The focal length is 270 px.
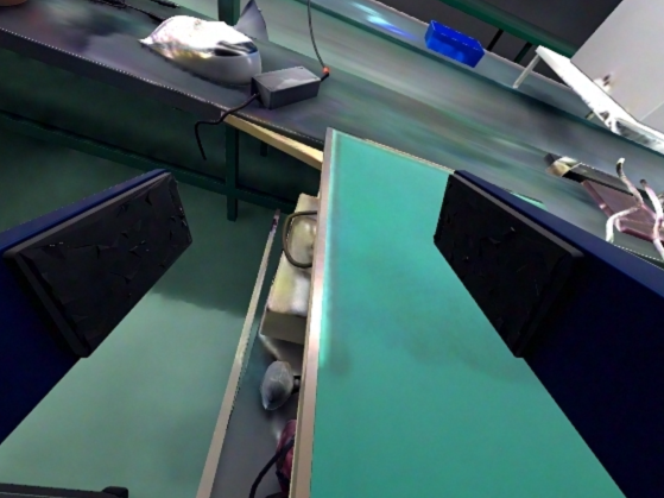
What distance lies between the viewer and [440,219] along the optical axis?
3.59 inches

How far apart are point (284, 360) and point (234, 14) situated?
0.814 meters

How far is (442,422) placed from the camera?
244mm

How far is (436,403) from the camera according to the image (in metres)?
0.253

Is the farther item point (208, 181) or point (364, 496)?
point (208, 181)

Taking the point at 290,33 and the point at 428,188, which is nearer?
the point at 428,188

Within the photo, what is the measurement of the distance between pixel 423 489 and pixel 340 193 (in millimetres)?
326

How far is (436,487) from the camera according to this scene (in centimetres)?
21.4

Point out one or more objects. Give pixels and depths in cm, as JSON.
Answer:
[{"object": "black power supply", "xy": [296, 90], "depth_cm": 55.3}]

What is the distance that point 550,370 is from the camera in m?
0.049

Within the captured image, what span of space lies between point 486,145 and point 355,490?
826mm

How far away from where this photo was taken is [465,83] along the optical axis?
1062 mm

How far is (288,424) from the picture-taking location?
407 millimetres

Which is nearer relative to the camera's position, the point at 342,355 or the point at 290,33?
the point at 342,355

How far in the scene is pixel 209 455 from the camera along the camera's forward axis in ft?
1.244

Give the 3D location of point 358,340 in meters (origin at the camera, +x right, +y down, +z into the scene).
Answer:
(0.027, 0.093, 0.265)

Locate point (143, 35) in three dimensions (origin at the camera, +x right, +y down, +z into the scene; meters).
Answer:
(-0.390, -0.441, 0.555)

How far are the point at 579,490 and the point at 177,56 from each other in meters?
0.832
